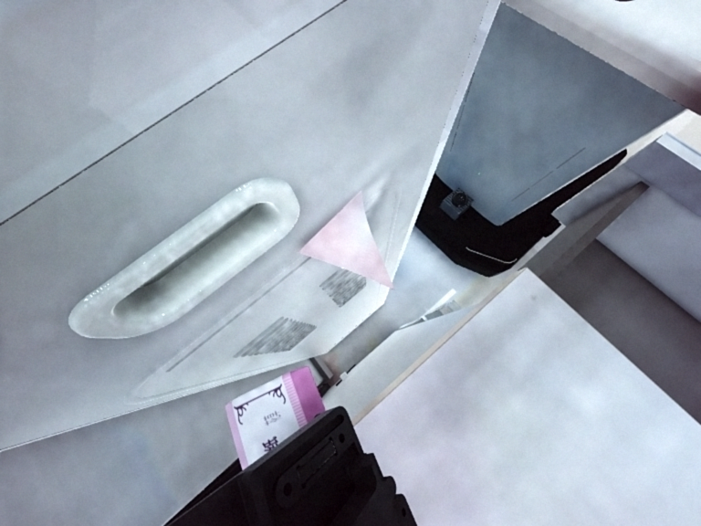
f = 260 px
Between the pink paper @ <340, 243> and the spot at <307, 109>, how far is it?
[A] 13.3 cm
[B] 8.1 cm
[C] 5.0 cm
[B]
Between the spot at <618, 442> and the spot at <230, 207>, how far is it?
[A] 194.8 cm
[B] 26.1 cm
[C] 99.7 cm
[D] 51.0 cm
[B]
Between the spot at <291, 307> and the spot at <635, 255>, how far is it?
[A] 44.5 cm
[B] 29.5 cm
[A]
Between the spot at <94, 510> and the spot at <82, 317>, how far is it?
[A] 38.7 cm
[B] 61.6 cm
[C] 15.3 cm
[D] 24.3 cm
[C]
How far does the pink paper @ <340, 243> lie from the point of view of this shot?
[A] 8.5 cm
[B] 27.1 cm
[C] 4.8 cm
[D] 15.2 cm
[D]
